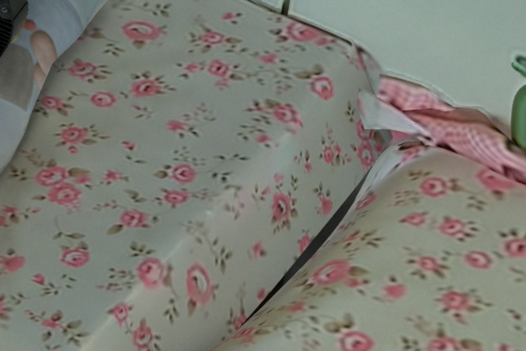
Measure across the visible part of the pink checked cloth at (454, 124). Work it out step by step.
True span ≈ 3.3 cm
Edges: (444, 148), (462, 107)
Span in pixels = √((462 − 444)² + (148 − 107)²) = 45 px
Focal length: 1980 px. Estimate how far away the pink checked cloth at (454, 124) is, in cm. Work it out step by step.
Depth = focal length × true span / span in pixels = 1980 × 3.3 / 45 = 145.2 cm
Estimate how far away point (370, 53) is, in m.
1.480
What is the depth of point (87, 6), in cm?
143.9
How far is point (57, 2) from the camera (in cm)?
141.9
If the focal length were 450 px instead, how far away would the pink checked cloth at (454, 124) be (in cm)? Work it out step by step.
Depth = focal length × true span / span in pixels = 450 × 3.3 / 45 = 33.0 cm
